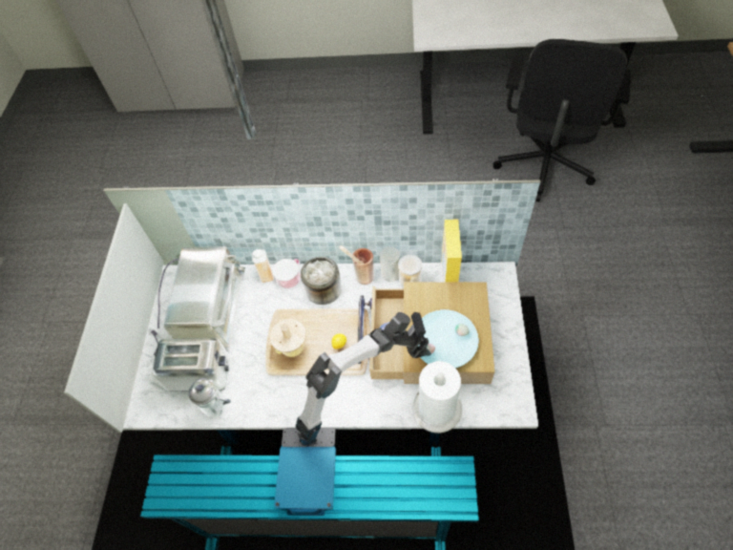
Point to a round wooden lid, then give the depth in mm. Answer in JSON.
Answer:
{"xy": [295, 336], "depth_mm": 2245}

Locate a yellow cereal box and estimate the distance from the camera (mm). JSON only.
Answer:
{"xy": [451, 261], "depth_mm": 2225}

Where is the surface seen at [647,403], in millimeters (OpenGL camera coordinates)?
(1404, -641, -2844)

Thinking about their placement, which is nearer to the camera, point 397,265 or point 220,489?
point 220,489

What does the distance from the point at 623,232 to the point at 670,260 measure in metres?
0.300

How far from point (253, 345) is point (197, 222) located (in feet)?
1.859

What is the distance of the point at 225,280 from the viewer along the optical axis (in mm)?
2381

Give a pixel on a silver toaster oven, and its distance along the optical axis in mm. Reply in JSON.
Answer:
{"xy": [199, 312], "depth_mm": 2240}

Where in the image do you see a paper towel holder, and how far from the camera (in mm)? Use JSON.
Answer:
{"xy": [454, 422], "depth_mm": 2131}

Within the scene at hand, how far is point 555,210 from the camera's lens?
11.605ft

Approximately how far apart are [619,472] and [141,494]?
7.505 feet

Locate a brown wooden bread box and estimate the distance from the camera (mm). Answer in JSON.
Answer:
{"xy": [390, 301], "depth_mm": 2432}

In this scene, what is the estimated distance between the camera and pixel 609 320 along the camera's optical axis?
310.6 centimetres

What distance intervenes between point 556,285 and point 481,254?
0.948 meters

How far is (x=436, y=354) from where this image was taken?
217.0cm

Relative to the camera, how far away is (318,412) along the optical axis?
1.979m

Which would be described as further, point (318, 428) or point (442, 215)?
point (442, 215)

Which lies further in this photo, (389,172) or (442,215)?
(389,172)

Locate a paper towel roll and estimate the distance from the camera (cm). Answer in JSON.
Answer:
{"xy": [437, 397], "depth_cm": 191.4}

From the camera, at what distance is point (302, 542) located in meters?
2.599

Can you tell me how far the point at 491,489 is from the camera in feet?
8.759

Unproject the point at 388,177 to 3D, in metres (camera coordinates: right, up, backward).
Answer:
(0.149, 0.649, -3.780)

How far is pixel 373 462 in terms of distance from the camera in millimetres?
2173
